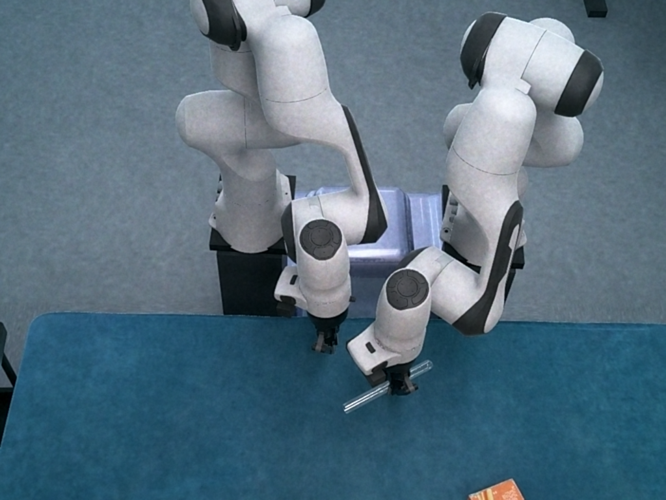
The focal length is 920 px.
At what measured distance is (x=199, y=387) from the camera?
1.777 m

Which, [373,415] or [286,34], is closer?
[286,34]

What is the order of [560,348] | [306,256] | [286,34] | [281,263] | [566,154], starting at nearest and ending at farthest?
[286,34]
[306,256]
[566,154]
[560,348]
[281,263]

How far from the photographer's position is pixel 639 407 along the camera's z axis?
70.30 inches

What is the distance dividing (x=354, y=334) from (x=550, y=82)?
0.714 m

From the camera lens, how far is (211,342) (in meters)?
1.835

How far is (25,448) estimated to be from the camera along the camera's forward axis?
1.693 meters

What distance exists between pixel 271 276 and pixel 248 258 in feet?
0.265

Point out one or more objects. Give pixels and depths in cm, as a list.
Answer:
- glass test tube (348, 406): 170.6 cm

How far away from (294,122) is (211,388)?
0.612m

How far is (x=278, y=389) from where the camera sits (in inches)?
70.08

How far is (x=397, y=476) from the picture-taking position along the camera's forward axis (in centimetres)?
168.7

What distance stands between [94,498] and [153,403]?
20.5 cm

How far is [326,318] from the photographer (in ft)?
5.251

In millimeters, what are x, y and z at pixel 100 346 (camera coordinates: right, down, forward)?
(-460, 191, 1820)

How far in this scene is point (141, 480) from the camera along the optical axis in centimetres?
166.6

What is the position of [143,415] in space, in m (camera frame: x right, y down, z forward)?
(-0.359, 0.312, 1.740)

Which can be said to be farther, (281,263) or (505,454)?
(281,263)
